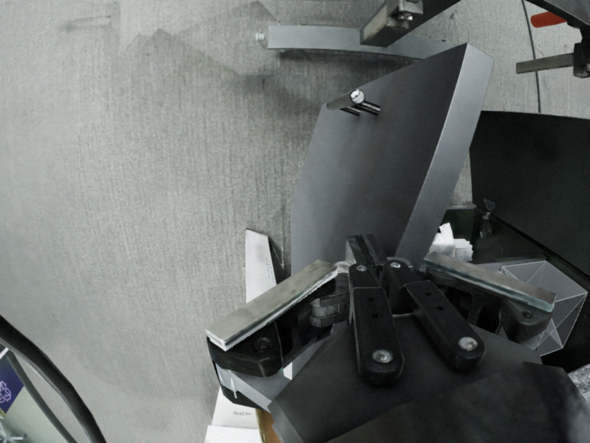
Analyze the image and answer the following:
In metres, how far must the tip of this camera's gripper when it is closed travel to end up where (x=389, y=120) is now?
0.11

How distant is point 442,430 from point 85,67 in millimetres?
1247

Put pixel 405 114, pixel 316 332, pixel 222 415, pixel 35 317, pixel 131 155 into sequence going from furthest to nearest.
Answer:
pixel 35 317, pixel 222 415, pixel 131 155, pixel 405 114, pixel 316 332

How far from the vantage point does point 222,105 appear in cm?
89.1

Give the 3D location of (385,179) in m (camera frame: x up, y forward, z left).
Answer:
(0.028, 0.198, -0.061)

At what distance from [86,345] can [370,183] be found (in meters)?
1.66

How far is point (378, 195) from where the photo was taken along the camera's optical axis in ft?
0.67

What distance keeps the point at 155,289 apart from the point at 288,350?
1166mm

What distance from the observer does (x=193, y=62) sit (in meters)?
0.84

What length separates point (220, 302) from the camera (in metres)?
1.13

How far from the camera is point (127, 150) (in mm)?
927

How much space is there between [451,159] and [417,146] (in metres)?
0.03

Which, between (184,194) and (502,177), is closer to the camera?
(502,177)

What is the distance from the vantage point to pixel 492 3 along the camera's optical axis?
0.75 meters

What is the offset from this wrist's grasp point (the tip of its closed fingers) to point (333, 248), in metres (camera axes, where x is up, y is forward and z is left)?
(-0.009, 0.114, 0.000)

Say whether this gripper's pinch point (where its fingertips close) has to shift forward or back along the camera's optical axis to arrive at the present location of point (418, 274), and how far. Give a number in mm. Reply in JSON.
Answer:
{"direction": "back", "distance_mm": 45}

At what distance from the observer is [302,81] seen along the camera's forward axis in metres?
0.87

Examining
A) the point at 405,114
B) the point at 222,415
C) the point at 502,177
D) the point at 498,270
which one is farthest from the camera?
the point at 222,415

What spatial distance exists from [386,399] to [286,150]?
0.92 meters

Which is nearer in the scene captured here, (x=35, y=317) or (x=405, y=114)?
(x=405, y=114)

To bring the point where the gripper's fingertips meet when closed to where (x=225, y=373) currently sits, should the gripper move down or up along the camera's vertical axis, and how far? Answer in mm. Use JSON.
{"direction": "down", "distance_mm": 30}

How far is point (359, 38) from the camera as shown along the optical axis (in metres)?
0.74

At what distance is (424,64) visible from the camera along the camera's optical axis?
170 millimetres

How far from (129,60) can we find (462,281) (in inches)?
43.52

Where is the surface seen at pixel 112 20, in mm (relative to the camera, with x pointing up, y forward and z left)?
(701, 767, 639)

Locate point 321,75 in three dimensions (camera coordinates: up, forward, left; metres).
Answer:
(0.451, 0.865, -0.081)

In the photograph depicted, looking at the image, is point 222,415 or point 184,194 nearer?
point 184,194
